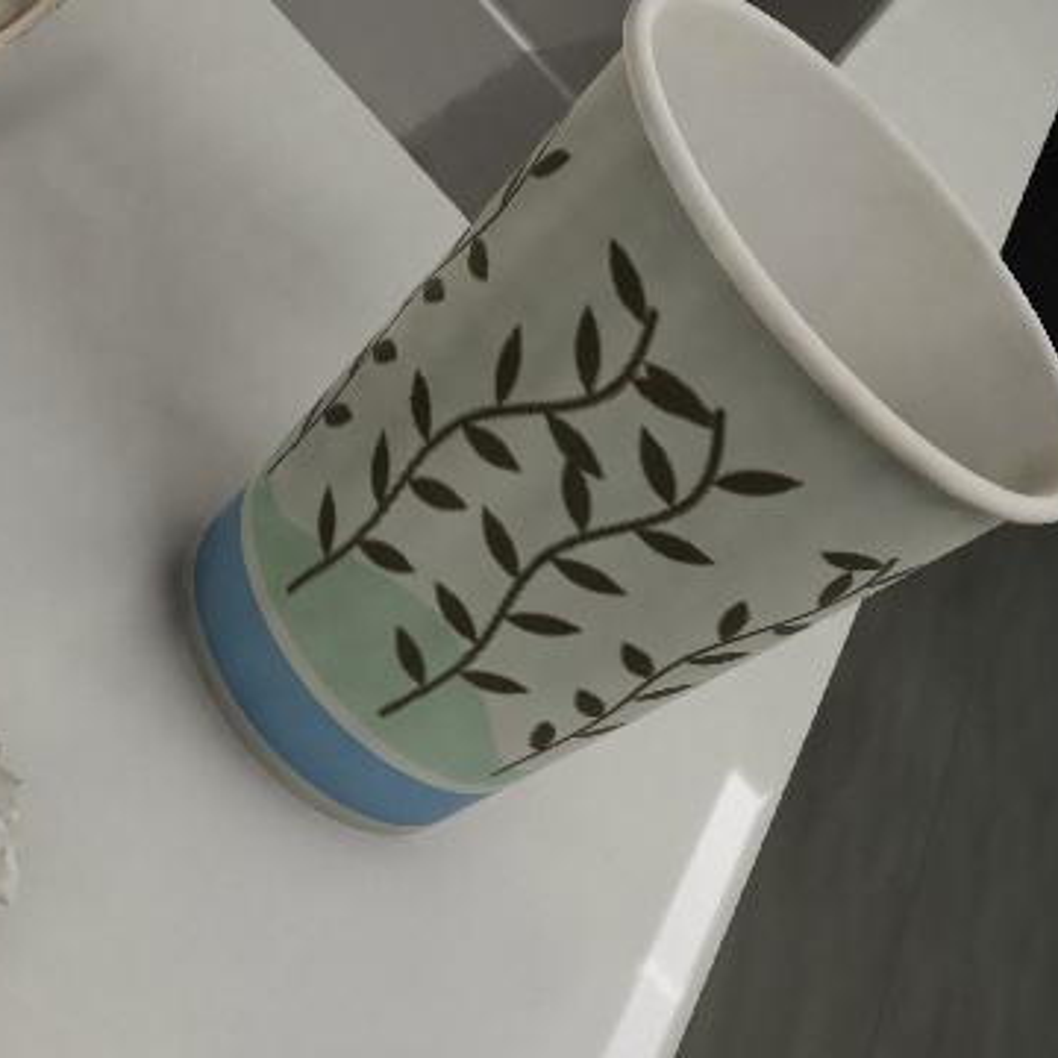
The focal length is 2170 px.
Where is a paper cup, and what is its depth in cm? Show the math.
Position in the image: (371, 601)
Edge pixels: (179, 585), (960, 204)
Apparent size = √((960 − 179)² + (585 − 204)²) = 869 px
Real size ≈ 13.2 cm
Depth = focal length × real size ÷ apparent size = 2170 × 13.2 ÷ 869 = 33.0 cm
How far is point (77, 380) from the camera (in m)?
0.353
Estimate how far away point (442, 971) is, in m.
0.329
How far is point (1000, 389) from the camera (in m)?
0.317
